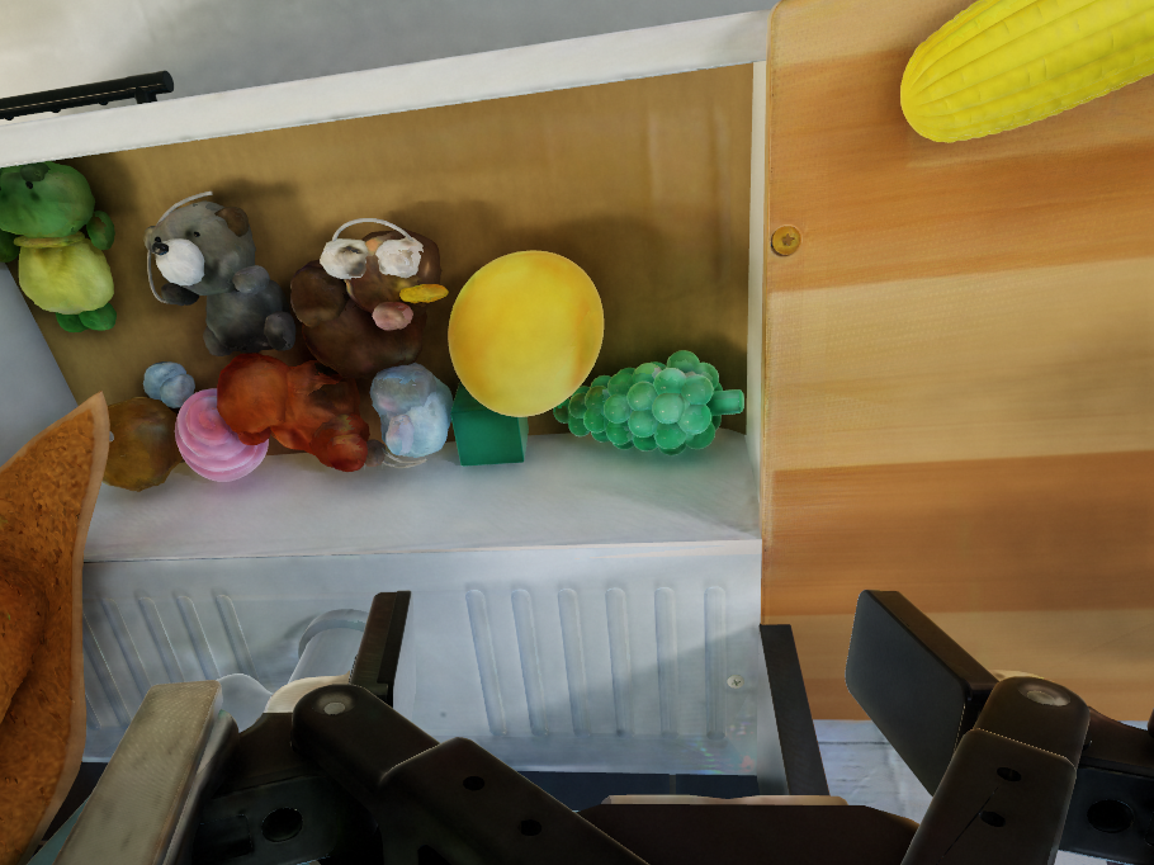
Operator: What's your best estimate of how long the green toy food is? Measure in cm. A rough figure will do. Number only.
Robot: 7
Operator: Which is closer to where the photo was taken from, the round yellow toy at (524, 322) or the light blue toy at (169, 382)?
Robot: round yellow toy
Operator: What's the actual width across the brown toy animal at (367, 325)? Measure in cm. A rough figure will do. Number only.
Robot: 6
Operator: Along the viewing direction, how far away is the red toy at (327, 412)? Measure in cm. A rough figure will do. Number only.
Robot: 37
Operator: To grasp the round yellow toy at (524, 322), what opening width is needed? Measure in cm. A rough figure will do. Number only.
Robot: 6
